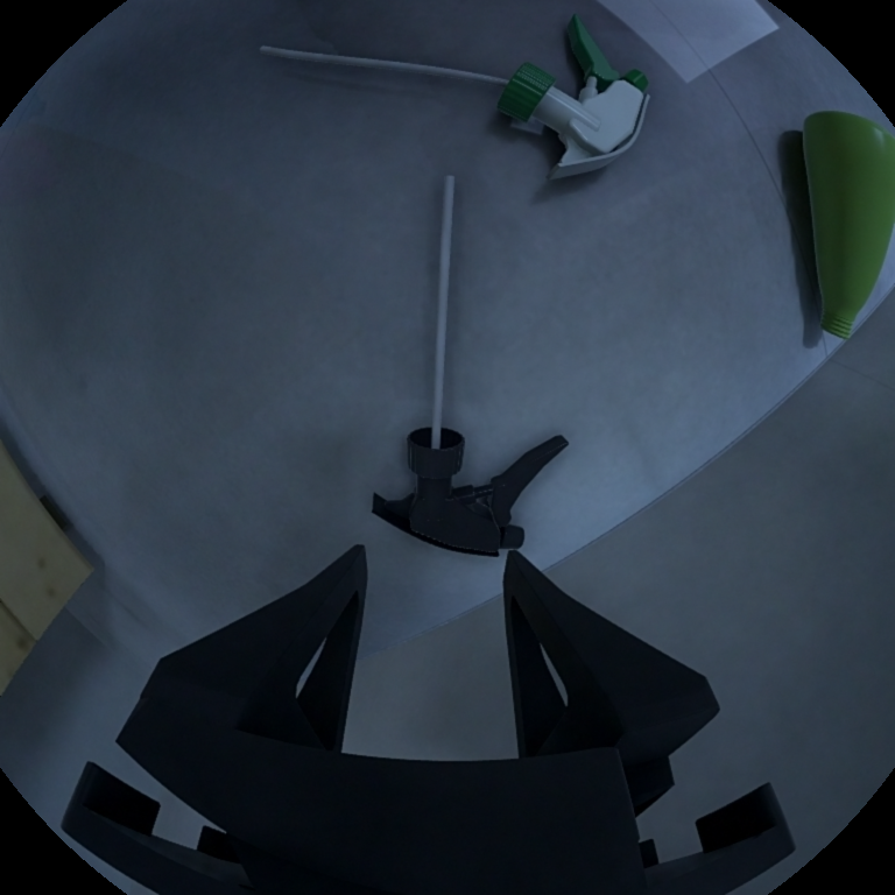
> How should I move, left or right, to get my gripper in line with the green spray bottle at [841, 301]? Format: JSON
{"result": "right"}
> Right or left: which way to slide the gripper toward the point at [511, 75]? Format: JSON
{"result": "right"}
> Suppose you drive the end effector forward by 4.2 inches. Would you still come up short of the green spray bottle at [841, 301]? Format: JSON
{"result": false}
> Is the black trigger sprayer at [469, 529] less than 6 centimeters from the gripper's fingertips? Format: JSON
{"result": false}
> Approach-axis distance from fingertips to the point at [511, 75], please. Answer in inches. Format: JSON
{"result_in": 3.7}
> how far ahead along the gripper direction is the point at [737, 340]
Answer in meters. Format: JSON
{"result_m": 0.094}
